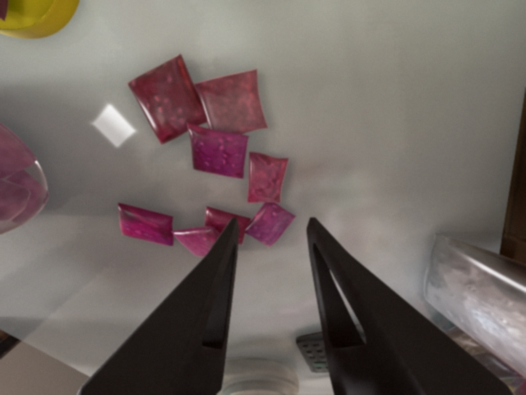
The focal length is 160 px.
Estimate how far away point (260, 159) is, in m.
0.13
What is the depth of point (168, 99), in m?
0.11
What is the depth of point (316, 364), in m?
0.27
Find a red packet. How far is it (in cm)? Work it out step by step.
Position in the image: (260, 174)
Edges: (266, 202), (268, 155)
Apparent size = √((268 - 266)² + (202 - 155)²) = 47 px
True size ≈ 4.3 cm
Depth = focal length × true size / apparent size = 160 × 4.3 / 47 = 14.6 cm
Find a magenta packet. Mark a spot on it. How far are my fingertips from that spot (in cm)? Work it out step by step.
Where the fingertips would meet: pixel (273, 223), depth ≈ 10.3 cm
Magenta packet: pixel (222, 152), depth ≈ 12.1 cm
Ahead = object depth - fingertip depth = 12.1 - 10.3 = 1.8 cm
Right of the fingertips ≈ -3.8 cm
Down from the fingertips ≈ -5.1 cm
Distance = √(ahead² + right² + down²) = √(1.8² + (-3.8)² + (-5.1)²) = 6.6 cm
